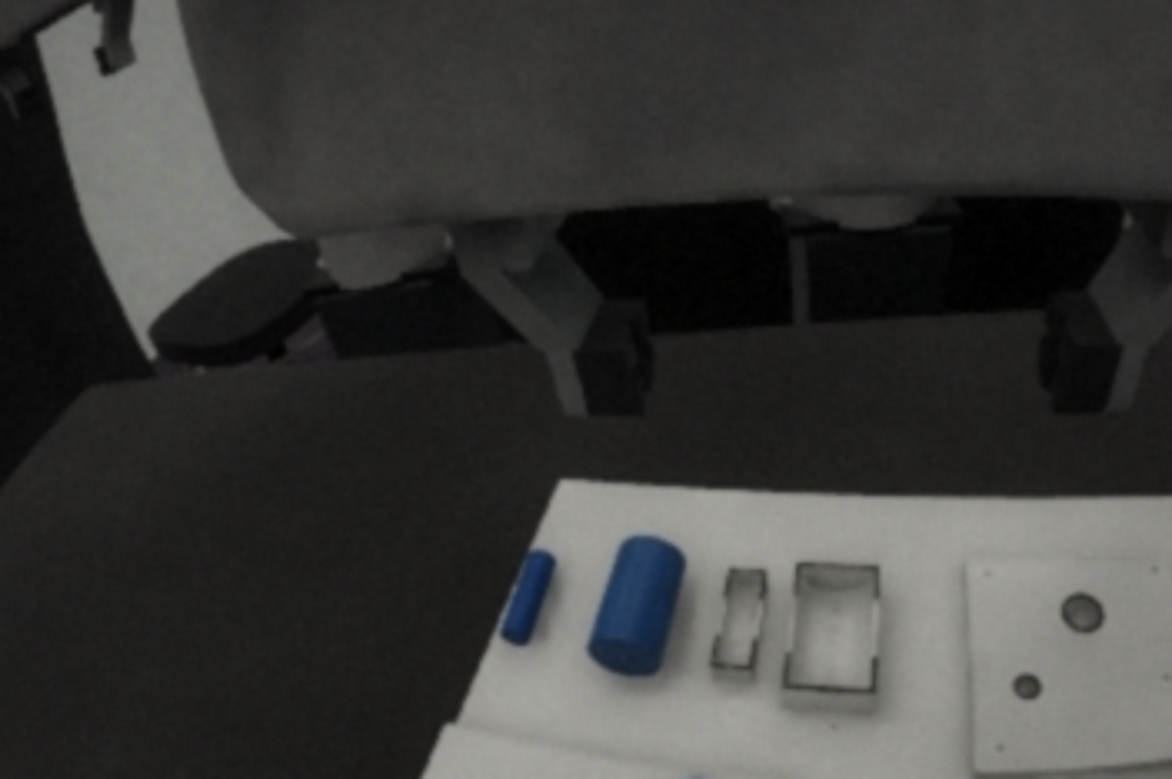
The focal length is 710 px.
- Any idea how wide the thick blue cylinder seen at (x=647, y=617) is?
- 3.3 cm
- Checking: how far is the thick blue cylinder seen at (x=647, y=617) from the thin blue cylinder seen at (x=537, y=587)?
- 6.9 cm
